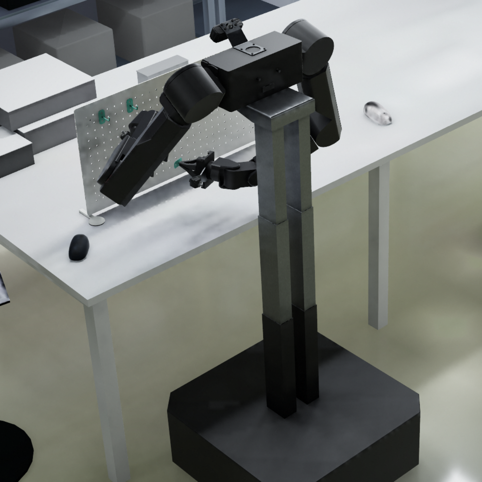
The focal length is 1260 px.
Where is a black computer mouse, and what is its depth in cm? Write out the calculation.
Pixel: (78, 240)
Opposite edges: (69, 247), (89, 247)
Size in the image = 89 - 69 = 20 px
Real size ≈ 6.0 cm
Depth = focal length * real size / size in the image = 1260 * 6.0 / 20 = 378.0 cm
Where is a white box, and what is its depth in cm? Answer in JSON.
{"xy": [39, 96], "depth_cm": 423.9}
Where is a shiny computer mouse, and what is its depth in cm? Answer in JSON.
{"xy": [381, 116], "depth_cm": 429.0}
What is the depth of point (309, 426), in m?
3.759
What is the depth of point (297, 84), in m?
3.582
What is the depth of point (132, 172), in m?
3.371
